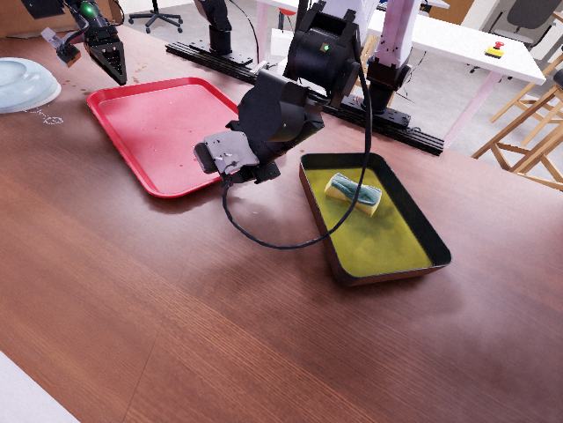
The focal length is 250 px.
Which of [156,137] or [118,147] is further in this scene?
[156,137]

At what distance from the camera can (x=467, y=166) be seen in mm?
629

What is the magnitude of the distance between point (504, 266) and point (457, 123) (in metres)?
1.451

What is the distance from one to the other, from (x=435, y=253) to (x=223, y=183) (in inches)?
14.53

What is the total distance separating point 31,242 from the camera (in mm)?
349

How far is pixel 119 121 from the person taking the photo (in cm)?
54.9

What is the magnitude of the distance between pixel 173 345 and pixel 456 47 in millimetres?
1611

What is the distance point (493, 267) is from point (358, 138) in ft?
1.286

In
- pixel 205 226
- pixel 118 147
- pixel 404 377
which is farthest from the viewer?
pixel 118 147

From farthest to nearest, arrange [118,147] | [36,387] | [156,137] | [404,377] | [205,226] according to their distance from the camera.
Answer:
[156,137], [118,147], [205,226], [404,377], [36,387]

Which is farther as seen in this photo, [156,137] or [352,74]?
[156,137]

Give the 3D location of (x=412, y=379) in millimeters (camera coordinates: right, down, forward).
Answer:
(159, 204, 303)

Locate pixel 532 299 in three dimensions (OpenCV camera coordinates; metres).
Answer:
(0.404, 0.141, 0.401)

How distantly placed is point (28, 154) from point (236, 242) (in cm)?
42.2

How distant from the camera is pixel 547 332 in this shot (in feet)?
1.203

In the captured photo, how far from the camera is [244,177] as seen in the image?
383 mm

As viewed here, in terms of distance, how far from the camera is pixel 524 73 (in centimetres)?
105.6

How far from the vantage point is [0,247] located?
0.339 m

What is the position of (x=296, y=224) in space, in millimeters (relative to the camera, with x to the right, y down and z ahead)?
(27, 22, 434)

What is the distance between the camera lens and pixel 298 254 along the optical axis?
0.396m

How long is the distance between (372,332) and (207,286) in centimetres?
23.1

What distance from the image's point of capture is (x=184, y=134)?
550 mm
